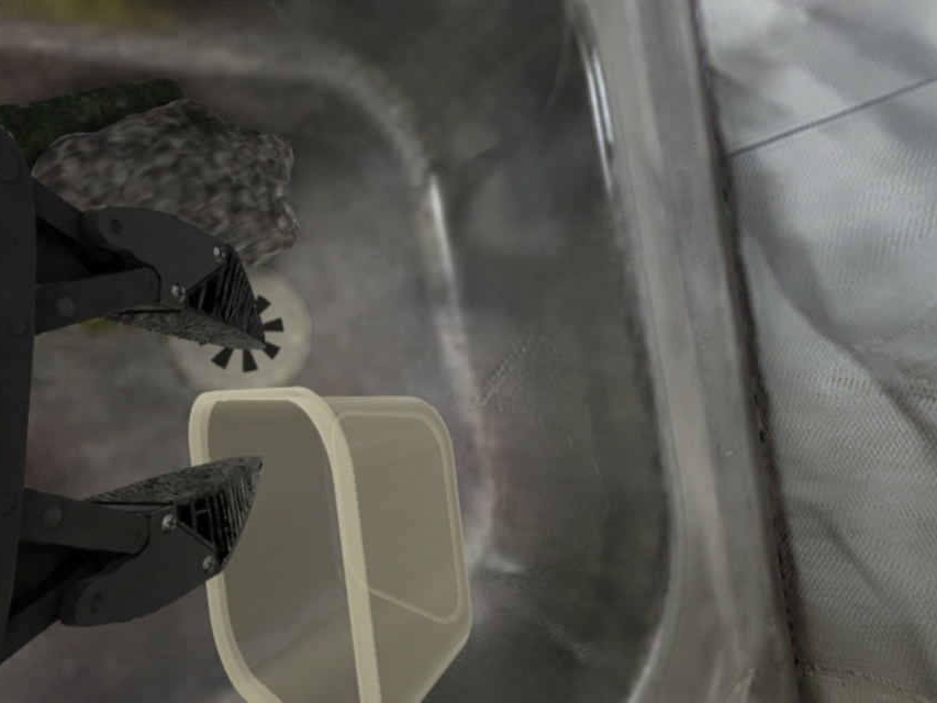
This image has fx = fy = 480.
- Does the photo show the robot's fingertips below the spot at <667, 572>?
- no
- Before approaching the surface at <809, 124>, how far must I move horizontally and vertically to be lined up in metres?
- 0.256 metres to the right, 0.137 metres up
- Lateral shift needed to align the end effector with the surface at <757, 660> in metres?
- 0.252 metres to the right
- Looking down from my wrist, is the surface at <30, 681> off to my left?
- yes
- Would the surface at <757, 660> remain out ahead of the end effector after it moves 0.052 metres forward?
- yes
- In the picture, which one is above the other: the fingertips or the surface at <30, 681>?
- the fingertips
